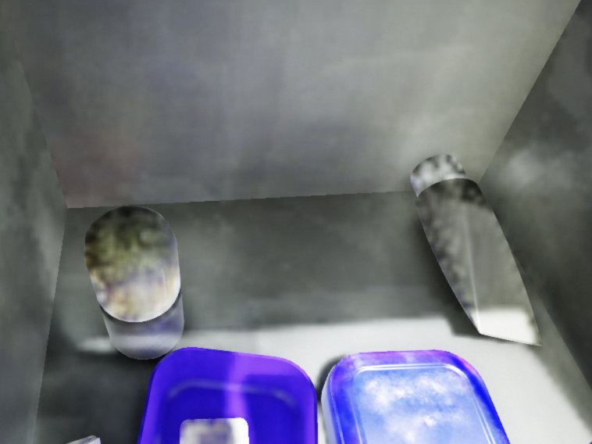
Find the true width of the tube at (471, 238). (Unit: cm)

3.5

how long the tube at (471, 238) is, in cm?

10.1

